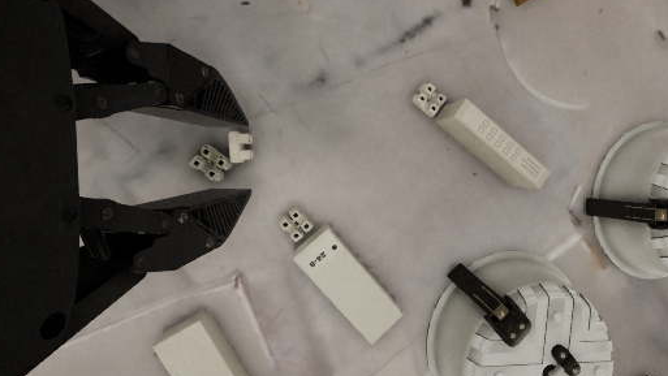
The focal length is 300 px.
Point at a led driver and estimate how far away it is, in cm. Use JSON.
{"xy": [367, 307], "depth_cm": 23.7}
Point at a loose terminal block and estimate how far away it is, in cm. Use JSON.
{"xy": [210, 173], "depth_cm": 21.7}
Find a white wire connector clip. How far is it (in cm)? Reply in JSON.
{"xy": [238, 155], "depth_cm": 21.5}
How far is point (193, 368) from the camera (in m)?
0.214
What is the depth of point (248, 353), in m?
0.239
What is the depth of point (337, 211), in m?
0.249
